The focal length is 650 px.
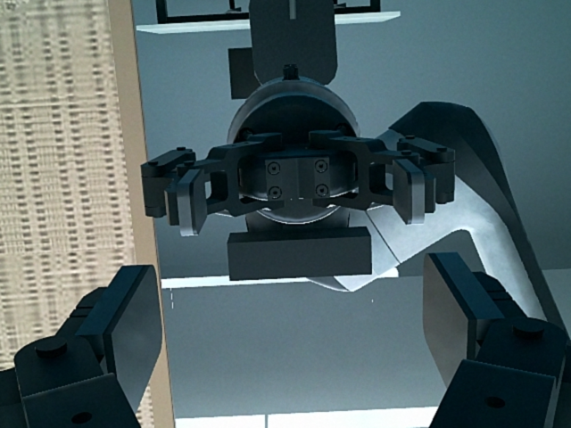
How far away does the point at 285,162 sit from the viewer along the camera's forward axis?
0.32 metres

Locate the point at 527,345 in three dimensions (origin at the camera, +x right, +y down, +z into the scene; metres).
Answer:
(0.038, 0.021, 0.104)

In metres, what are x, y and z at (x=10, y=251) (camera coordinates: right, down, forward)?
(-0.394, 0.054, 0.937)

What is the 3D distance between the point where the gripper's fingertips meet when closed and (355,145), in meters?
0.18

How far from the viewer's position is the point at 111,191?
923 millimetres

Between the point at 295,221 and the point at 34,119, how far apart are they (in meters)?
0.63

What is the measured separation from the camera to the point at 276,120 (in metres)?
0.37

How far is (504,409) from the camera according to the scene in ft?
0.26

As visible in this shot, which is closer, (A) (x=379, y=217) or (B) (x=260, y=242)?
(B) (x=260, y=242)

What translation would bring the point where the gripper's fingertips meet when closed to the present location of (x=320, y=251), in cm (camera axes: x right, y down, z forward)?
(2.1, 0.4, 25.6)

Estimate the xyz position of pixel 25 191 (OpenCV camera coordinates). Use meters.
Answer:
(-0.364, -0.032, 0.917)

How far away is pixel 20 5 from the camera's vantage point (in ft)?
2.81

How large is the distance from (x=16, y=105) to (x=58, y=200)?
14.0 cm

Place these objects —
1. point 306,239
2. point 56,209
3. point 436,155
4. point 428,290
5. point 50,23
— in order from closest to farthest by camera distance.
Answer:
point 428,290
point 436,155
point 306,239
point 50,23
point 56,209

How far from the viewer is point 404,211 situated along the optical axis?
27.1 cm

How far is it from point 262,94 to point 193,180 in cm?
15.8

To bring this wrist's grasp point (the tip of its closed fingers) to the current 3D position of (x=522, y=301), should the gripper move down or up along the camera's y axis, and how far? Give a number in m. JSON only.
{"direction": "down", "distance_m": 0.046}

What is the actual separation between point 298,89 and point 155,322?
0.929 feet

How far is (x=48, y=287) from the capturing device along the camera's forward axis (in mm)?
953

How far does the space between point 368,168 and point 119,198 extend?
0.67 meters

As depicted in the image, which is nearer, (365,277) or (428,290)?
(428,290)

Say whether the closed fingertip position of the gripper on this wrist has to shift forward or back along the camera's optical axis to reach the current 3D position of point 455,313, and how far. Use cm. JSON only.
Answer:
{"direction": "back", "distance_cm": 2.9}

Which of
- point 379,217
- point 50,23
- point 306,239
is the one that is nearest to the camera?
point 306,239

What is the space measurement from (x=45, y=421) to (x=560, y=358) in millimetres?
74

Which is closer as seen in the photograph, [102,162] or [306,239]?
[306,239]

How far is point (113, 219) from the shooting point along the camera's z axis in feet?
3.06

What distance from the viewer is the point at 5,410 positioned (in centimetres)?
10.3
